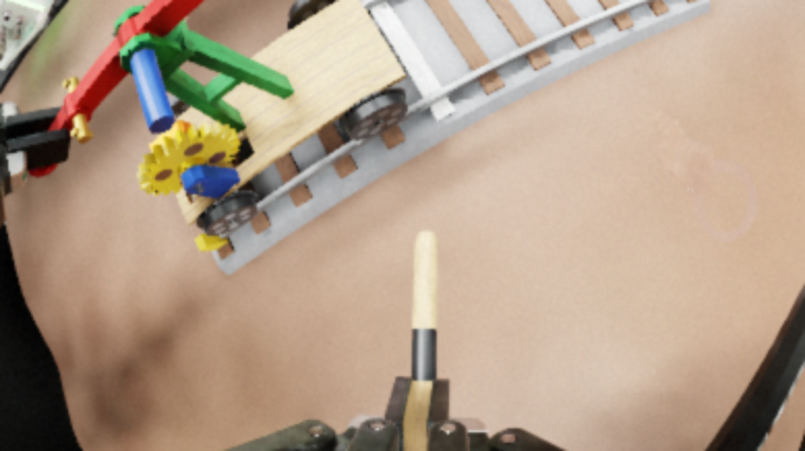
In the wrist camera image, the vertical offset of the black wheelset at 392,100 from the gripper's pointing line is 6 in up.
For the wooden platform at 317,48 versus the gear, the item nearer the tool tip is the gear.
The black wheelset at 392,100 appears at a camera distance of 10 in.
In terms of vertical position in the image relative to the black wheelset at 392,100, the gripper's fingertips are further down.
